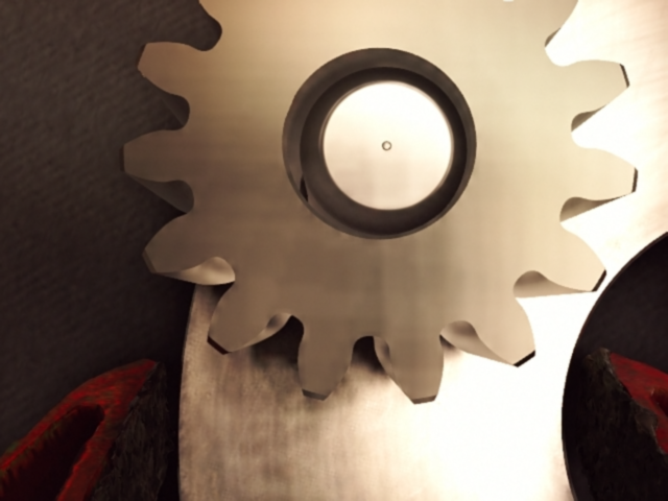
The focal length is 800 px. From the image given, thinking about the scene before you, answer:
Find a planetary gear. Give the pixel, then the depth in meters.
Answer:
[247,116], 0.065 meters

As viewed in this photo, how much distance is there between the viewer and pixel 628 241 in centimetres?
9.1

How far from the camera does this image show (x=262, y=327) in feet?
0.208

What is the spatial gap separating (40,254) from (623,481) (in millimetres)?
71

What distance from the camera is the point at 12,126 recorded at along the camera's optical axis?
100 mm

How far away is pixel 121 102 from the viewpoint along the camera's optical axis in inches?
3.95

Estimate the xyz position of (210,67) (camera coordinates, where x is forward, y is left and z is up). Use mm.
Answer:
(65, 10, 15)

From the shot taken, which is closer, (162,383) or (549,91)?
(549,91)

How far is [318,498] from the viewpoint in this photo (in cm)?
8.8

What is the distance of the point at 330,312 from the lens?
0.208ft

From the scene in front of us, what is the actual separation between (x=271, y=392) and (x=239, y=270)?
2.9cm

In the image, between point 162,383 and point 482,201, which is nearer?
point 482,201

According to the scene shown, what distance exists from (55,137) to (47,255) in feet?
0.049

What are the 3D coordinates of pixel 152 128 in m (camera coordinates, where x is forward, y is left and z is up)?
(0.100, 0.023, 0.015)

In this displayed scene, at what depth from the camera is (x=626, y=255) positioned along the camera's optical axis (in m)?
0.091

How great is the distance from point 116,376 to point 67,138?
32 mm

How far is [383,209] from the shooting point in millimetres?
65
